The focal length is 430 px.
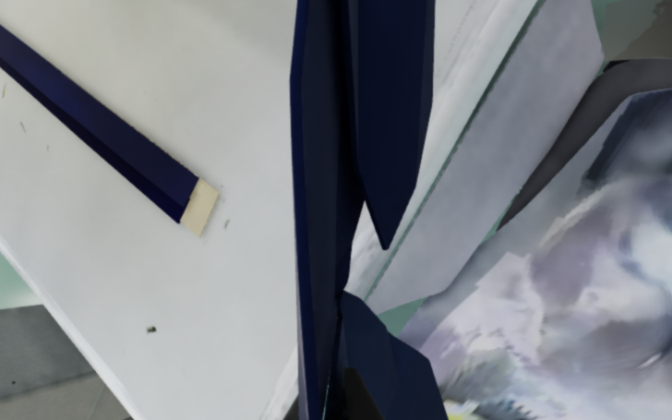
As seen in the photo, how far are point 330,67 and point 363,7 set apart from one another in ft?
0.074

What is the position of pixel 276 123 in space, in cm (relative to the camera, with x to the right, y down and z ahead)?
(-4.2, -6.2, 30.4)

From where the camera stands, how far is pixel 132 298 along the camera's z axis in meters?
0.362

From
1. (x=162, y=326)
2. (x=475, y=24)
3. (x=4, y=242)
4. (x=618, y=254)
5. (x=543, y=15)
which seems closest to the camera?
(x=475, y=24)

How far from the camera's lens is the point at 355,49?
85 mm

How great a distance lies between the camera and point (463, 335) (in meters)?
0.427

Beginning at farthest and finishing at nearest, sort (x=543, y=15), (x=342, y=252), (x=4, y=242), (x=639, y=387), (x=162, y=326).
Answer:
(x=4, y=242), (x=639, y=387), (x=162, y=326), (x=543, y=15), (x=342, y=252)

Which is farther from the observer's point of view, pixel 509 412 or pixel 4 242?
pixel 4 242

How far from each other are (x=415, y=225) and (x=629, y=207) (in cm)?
24.1

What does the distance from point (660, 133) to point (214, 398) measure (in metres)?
0.458

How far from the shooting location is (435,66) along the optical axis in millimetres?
254

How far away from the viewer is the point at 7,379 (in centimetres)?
55.4

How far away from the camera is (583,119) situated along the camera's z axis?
0.473 m

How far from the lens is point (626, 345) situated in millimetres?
383

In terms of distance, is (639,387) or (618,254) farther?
(618,254)

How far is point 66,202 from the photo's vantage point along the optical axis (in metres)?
0.414

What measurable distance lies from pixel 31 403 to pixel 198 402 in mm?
404

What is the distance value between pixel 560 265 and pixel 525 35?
255 mm

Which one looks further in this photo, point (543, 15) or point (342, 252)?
point (543, 15)

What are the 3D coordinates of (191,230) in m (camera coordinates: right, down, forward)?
(-0.113, 0.016, 0.332)

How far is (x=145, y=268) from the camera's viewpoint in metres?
0.357

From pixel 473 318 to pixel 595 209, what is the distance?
0.530 feet

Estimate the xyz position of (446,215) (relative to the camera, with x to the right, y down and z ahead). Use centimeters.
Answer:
(8.9, 0.5, 34.9)
